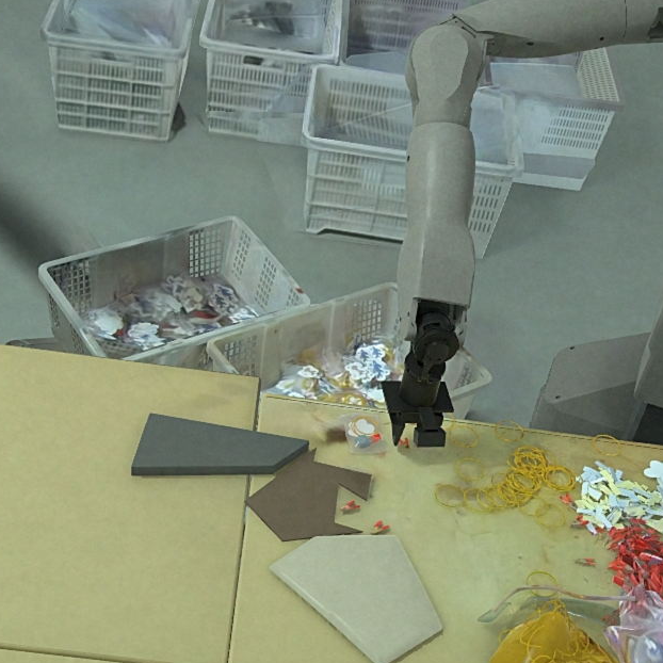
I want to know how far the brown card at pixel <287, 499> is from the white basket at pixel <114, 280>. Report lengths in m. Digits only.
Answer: 1.0
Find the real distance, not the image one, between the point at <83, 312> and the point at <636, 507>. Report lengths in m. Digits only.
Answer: 1.3
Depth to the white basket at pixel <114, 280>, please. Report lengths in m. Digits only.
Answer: 2.7
